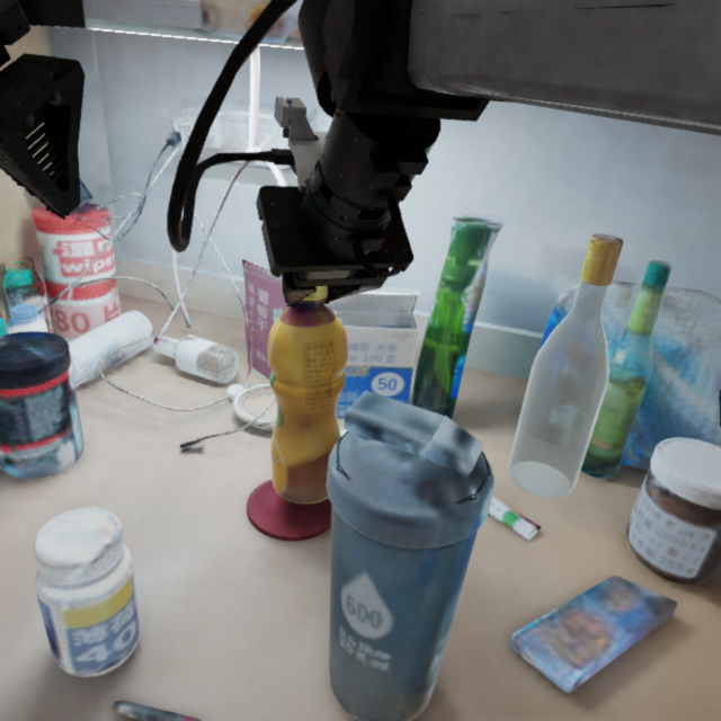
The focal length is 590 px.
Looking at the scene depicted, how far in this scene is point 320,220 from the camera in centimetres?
37.3

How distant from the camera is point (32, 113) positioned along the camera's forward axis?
27.6cm

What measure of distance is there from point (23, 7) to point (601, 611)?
56.4 cm

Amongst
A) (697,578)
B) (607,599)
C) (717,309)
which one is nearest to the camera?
(607,599)

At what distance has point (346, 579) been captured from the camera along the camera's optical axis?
1.133 ft

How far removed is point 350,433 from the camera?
0.342m

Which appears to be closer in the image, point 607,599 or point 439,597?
point 439,597

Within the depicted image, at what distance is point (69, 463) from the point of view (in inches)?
23.56

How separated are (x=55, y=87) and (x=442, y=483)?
0.273 metres

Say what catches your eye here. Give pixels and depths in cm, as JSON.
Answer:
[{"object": "white toothpaste tube", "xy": [525, 527], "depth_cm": 57.7}, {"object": "tall green container", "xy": [463, 278], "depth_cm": 66.4}, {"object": "dark jar", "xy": [29, 446], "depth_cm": 56.3}, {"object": "clear bottle", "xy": [539, 444], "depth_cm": 60.0}, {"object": "yellow juice bottle", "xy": [308, 394], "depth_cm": 48.8}, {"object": "flat blue box", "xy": [599, 634], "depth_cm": 45.8}]

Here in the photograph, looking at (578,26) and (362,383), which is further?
(362,383)

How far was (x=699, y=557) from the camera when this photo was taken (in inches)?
20.19

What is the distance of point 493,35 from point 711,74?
0.089 meters

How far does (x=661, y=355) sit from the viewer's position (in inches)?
24.89

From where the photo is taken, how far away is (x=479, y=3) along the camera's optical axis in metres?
0.204

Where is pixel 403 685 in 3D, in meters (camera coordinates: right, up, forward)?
(0.027, -0.205, 0.373)

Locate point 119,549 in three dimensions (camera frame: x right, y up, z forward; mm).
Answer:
(-157, -123, 385)

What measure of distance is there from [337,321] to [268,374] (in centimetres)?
32.5
